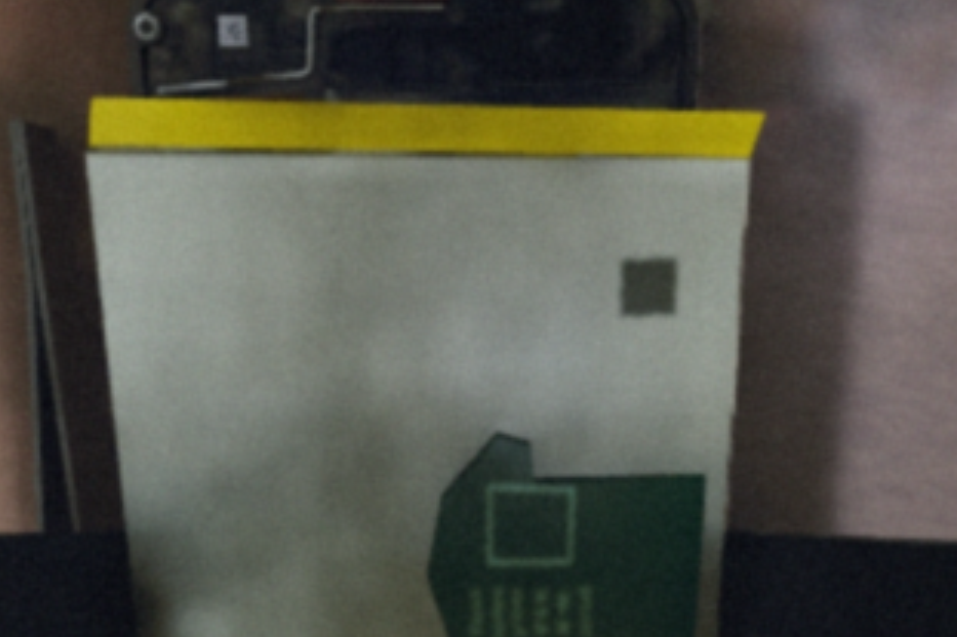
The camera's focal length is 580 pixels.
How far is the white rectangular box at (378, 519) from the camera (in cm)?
6.7
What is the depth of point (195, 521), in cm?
6.8
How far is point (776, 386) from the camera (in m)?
0.094
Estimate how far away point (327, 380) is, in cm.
6.5
